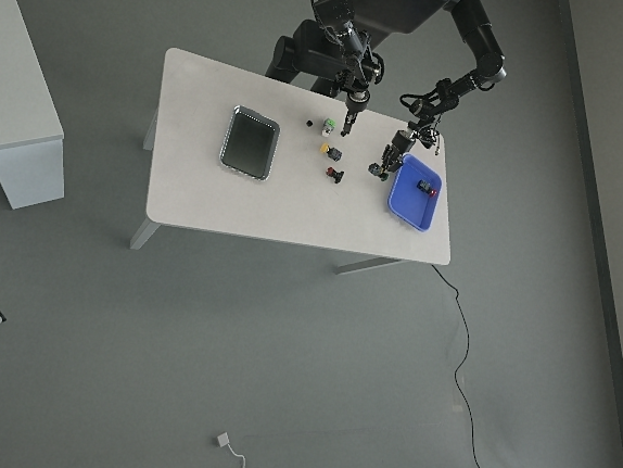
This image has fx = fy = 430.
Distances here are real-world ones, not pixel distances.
distance from point (91,161) to point (442,401)	2.3 m.
distance from the blue tray near (412,168) to the metal tray near (244,140)	0.7 m.
distance from point (379,151) to point (112,100)	1.3 m.
distance from point (271,51) to point (347,199)	1.3 m.
the metal tray near (244,140)/the blue tray near (412,168) closer to camera	The metal tray.
point (112,100) distance to camera	2.0 m.
